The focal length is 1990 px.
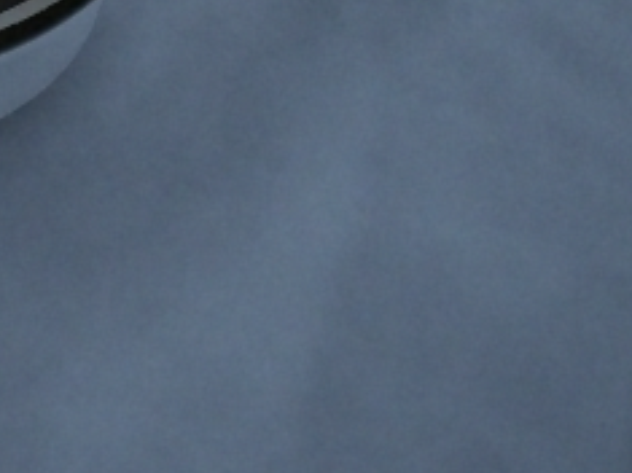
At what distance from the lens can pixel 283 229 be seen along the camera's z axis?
42.30 inches

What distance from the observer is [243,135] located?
111.2 cm

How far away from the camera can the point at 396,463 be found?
994mm

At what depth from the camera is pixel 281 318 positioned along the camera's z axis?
1038 mm

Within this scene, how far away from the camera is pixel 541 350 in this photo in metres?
1.047

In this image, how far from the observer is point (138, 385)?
1002 millimetres

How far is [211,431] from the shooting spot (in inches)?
39.01

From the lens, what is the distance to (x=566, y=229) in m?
1.098

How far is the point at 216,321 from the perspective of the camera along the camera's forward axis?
1032mm
